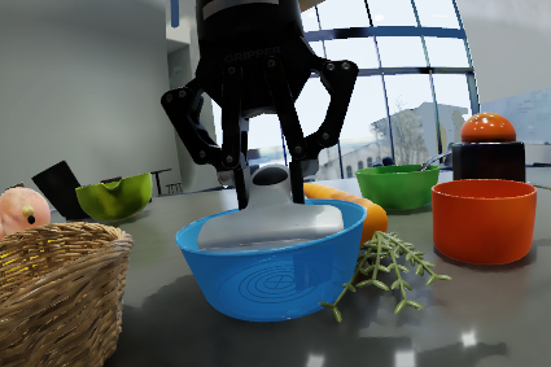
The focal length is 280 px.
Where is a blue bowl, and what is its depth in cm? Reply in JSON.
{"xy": [310, 280], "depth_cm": 12.6}
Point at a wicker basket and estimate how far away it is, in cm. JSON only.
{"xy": [29, 354], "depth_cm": 5.1}
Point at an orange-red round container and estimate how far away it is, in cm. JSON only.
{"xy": [482, 235], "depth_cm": 14.4}
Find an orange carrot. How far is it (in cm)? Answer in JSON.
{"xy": [376, 227], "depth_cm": 19.7}
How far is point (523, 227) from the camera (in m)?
0.13
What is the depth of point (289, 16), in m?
0.14
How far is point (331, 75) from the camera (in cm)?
15.8
